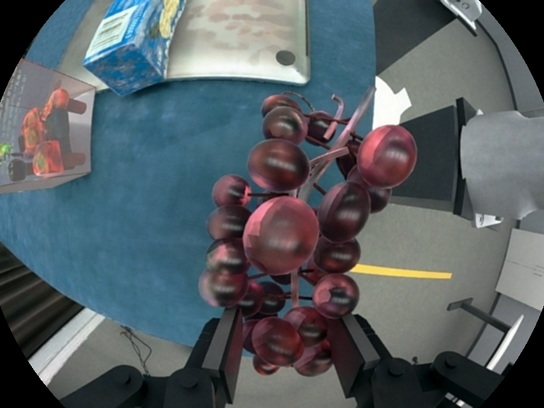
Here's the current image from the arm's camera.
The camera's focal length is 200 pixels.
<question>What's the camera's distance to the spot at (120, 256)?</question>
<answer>13.9 centimetres.</answer>
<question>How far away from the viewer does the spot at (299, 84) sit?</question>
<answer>14.0 centimetres.</answer>
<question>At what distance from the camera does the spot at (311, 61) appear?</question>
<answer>14.5 centimetres.</answer>
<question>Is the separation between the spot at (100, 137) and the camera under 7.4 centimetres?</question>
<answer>No.</answer>
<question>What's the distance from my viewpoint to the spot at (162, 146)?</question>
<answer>13.7 centimetres.</answer>
